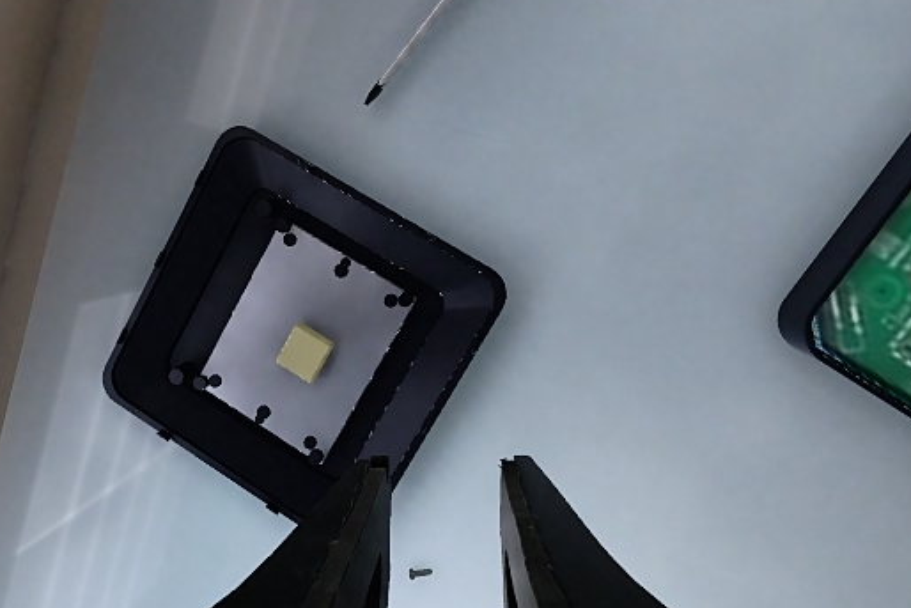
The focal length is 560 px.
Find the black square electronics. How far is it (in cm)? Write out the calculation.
Pixel: (229, 348)
Edges: (156, 258), (435, 421)
Size in the image = sqrt((435 - 156)**2 + (421 - 258)**2) = 323 px
True size ~ 10.8 cm
Depth = focal length * true size / size in the image = 560 * 10.8 / 323 = 18.7 cm
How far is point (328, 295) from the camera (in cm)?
18.4
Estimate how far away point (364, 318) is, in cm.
18.3
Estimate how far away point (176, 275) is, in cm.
19.2
